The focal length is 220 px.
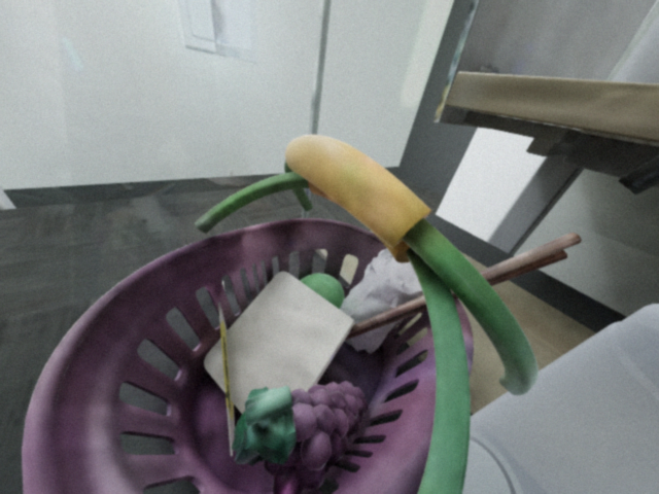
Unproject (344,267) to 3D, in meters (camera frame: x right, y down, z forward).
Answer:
(0.020, 0.026, 0.289)

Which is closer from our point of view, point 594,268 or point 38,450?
point 38,450

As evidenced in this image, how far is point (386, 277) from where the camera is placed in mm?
166

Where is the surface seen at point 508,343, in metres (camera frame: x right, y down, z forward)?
(0.054, 0.029, 0.066)

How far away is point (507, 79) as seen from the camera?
181 millimetres

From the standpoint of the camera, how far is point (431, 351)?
0.139m

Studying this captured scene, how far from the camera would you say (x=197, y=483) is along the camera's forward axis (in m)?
0.104

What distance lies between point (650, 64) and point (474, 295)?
0.980 m

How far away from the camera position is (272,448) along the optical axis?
7.3cm

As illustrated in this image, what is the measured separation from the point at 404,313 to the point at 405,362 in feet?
0.121

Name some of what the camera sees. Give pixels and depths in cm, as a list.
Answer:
- chopsticks [519, 271]: 13.9 cm
- purple basket [78, 376]: 8.5 cm
- toy grapes [280, 417]: 7.6 cm

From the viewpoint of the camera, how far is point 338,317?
16.2 centimetres

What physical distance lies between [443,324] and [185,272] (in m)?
0.145

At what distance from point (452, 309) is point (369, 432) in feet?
0.328

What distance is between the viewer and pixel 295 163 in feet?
0.304

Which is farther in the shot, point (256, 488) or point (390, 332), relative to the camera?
point (390, 332)

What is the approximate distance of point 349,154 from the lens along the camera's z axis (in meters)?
0.072

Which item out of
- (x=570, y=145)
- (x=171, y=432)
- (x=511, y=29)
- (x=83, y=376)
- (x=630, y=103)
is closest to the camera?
(x=83, y=376)
